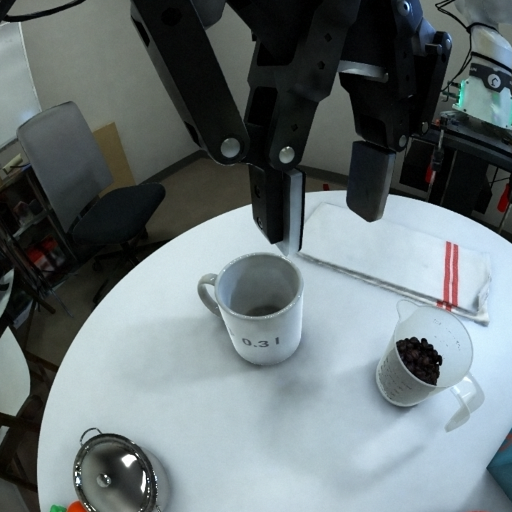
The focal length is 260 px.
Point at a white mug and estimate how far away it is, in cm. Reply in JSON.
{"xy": [269, 300], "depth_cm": 31.3}
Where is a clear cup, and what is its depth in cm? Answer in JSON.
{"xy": [468, 392], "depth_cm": 14.9}
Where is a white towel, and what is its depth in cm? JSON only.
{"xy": [428, 262], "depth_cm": 34.5}
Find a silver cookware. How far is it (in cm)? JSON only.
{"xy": [109, 468], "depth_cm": 15.1}
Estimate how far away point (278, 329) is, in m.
0.222
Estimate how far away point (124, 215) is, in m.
1.057
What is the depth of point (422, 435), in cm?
19.0
